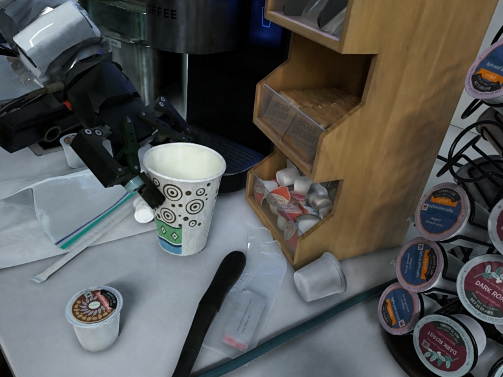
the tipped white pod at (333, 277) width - 4.1 centimetres.
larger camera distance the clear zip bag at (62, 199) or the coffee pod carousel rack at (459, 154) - The clear zip bag.
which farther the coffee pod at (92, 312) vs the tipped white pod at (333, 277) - The tipped white pod.
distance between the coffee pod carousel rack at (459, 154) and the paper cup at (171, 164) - 30.5 centimetres.
